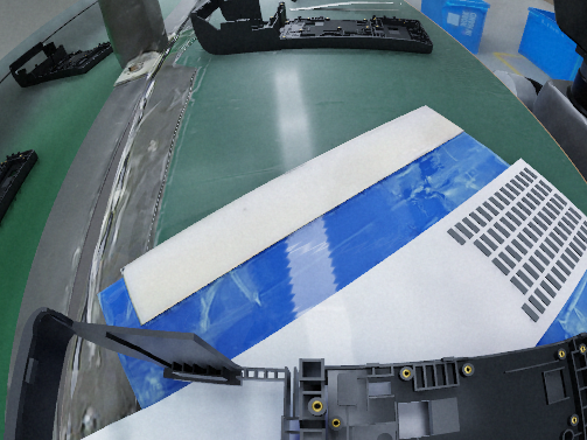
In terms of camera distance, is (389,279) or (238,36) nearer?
(389,279)

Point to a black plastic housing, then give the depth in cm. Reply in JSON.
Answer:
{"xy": [495, 409], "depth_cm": 7.2}

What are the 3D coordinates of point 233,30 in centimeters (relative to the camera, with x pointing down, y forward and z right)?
(-16.5, 24.9, -5.4)

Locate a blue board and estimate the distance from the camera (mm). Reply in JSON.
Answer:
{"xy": [430, 184], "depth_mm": 144}

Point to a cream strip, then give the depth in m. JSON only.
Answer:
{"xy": [329, 183], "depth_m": 0.148}

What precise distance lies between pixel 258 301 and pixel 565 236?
0.144 m

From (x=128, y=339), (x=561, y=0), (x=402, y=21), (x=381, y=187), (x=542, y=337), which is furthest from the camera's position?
(x=402, y=21)

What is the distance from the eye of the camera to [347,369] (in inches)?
3.36

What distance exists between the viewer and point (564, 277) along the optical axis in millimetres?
104

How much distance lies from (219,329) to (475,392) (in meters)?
0.090

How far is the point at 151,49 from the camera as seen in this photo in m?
0.276

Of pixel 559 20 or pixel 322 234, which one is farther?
pixel 559 20

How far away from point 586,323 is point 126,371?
190mm

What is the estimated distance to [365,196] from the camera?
144mm

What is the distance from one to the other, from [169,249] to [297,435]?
9.2cm

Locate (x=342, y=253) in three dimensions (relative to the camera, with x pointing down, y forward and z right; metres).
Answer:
(0.013, 0.127, 0.019)

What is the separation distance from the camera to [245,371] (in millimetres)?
87

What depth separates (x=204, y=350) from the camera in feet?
0.231

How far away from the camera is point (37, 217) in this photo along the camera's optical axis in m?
0.176

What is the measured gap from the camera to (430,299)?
4.29 inches
